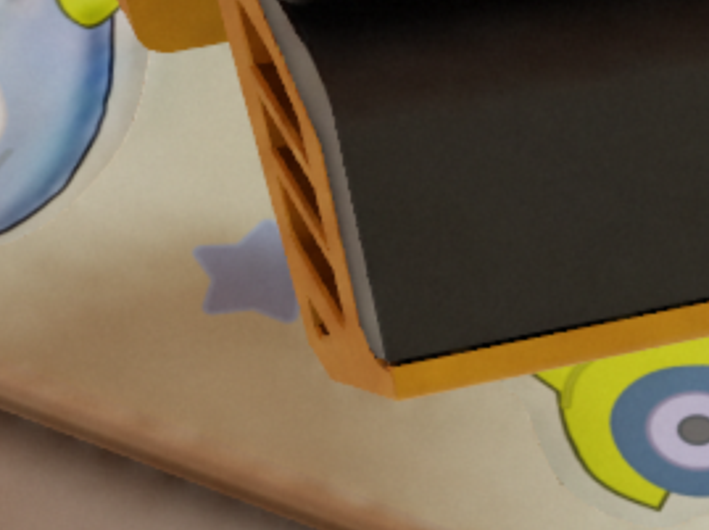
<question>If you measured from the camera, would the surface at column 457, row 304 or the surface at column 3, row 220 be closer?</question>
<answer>the surface at column 457, row 304</answer>
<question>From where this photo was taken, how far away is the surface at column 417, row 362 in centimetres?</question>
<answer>around 32.8 cm</answer>
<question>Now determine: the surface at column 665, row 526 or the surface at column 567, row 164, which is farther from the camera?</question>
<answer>the surface at column 665, row 526</answer>
